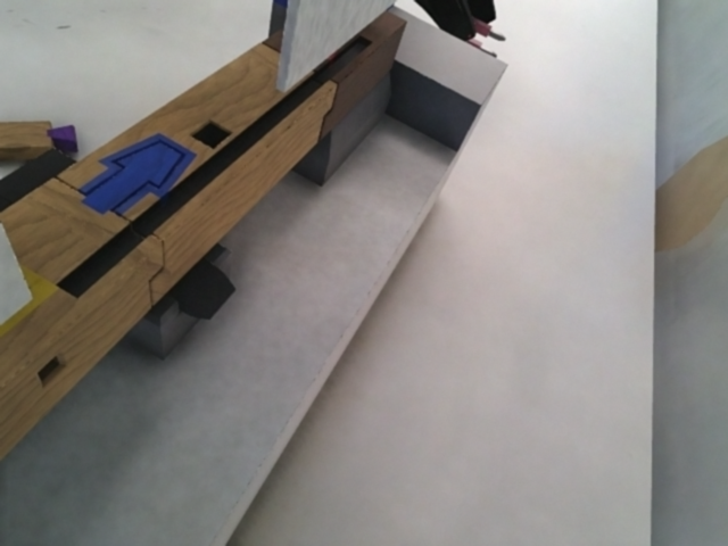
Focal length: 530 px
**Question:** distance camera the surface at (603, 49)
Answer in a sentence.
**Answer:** Measured from the camera, the surface at (603, 49) is 24.4 in away.

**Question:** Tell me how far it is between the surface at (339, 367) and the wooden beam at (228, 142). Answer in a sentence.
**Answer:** In the real scene, the surface at (339, 367) and the wooden beam at (228, 142) are separated by 5.9 in, point to point.

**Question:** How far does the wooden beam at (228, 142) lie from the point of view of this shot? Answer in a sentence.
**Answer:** Measured from the camera, the wooden beam at (228, 142) is 6.7 in away.

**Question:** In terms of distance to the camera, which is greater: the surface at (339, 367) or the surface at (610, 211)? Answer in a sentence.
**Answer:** Of the surface at (339, 367) and the surface at (610, 211), the one with the larger depth is the surface at (610, 211).

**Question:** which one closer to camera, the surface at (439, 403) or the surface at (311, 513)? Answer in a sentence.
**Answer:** From the camera's viewpoint, the closer of the surface at (439, 403) and the surface at (311, 513) is the surface at (311, 513).

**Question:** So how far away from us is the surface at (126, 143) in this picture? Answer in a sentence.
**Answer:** The distance between the lens and the surface at (126, 143) is 6.2 in.

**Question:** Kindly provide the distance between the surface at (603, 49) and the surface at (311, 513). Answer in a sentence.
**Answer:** The estimated distance from the surface at (311, 513) to the surface at (603, 49) is 24.3 in.

